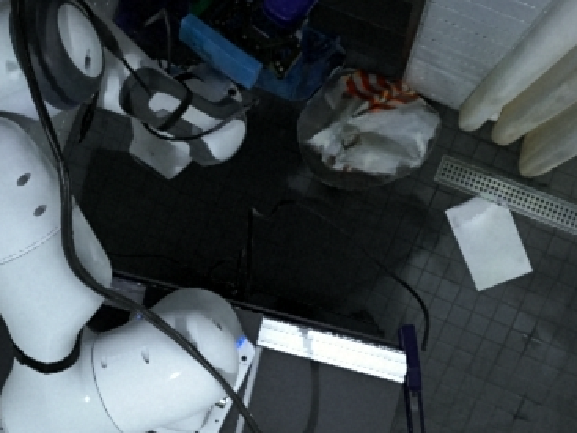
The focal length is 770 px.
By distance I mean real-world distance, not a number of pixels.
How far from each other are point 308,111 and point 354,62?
0.269 metres

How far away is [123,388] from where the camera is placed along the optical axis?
0.724 metres

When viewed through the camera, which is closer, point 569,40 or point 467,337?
point 569,40

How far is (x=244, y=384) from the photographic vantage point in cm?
110.1

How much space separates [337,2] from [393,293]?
0.760 meters

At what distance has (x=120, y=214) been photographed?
2076 mm

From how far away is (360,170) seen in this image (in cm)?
186.9

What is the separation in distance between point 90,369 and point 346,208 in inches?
52.78

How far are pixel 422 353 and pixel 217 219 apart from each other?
0.634m

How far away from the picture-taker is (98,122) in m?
2.082

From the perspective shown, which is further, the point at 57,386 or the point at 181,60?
the point at 181,60

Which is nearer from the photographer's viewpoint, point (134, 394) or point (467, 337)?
point (134, 394)

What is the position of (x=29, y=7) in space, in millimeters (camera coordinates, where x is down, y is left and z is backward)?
(-178, 220, -651)

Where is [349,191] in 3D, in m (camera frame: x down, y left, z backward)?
(-0.064, -0.157, -2.020)

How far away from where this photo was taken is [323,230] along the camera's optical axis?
6.647ft

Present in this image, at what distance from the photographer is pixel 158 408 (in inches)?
28.74

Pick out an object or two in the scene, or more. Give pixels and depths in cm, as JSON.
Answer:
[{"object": "white carrier bag", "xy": [345, 140], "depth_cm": 188.5}]

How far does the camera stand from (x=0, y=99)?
0.663 metres
